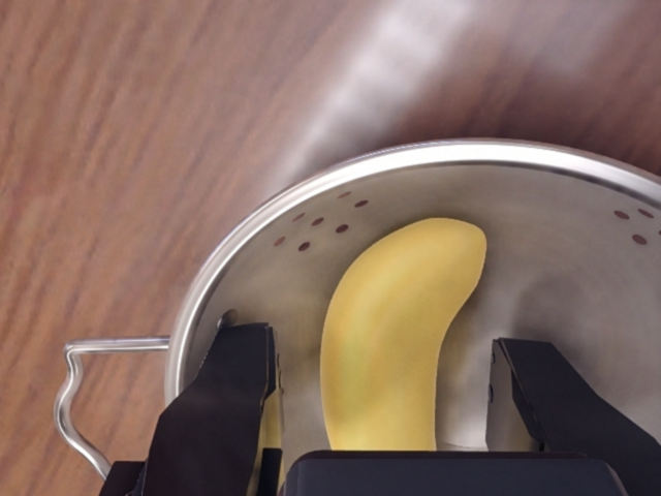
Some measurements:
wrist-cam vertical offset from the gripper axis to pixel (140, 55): 2.2 in up
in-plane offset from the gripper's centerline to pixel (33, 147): 2.9 in left and 1.4 in up
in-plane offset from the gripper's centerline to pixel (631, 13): 1.5 in right and 2.6 in up
